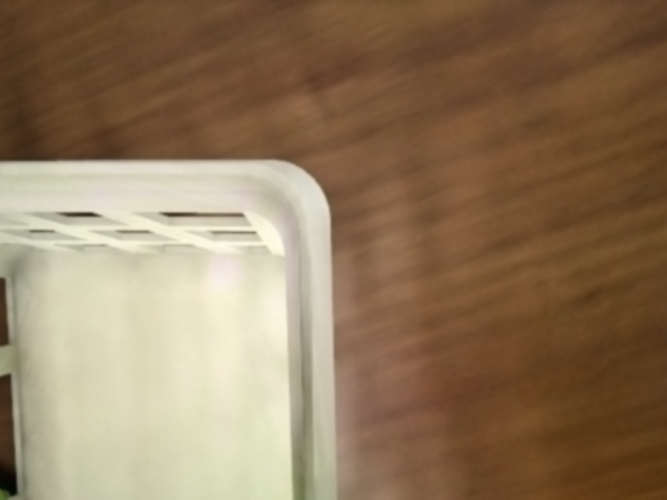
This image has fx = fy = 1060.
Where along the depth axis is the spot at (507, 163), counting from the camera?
I'd say 18.3 cm.

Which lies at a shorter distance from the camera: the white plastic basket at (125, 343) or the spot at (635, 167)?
I'd say the spot at (635, 167).

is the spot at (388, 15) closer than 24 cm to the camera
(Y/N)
Y

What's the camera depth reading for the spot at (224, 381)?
I'd say 20.1 cm.

